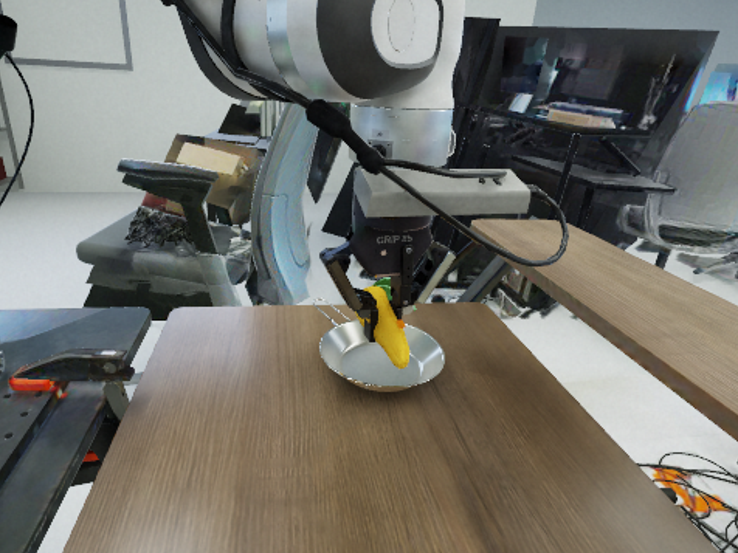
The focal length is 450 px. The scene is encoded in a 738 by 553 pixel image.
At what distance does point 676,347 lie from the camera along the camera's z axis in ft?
1.118

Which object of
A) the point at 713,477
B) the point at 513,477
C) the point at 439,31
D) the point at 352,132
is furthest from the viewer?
the point at 713,477

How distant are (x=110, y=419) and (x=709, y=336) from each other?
1.715 feet

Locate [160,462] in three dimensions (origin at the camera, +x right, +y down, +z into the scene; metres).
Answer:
(-0.170, 0.151, 0.358)

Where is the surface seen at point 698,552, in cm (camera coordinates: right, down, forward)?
(23.0, 19.4, 33.5)

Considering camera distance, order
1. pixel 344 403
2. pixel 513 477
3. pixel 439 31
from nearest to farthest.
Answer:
1. pixel 439 31
2. pixel 513 477
3. pixel 344 403

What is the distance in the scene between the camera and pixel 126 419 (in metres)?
0.399

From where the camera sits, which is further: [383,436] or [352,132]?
[383,436]

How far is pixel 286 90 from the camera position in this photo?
289 mm

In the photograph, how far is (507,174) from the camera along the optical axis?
0.368m

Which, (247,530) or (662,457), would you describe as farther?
(662,457)

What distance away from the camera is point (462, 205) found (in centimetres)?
34.0

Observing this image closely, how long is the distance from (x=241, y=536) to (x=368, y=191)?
0.254 m

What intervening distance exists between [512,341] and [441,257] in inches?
8.01

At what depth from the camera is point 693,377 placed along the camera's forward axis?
0.307 metres

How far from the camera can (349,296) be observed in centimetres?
42.3

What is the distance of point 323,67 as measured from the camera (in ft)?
0.886

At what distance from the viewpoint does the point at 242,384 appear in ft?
1.501

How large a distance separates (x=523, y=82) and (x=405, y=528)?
2094 millimetres

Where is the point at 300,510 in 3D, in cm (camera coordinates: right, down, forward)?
(-5.1, 17.2, 33.2)

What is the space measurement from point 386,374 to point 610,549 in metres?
0.237

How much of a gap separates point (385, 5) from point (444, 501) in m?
0.347

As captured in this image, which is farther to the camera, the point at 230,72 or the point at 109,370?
the point at 109,370
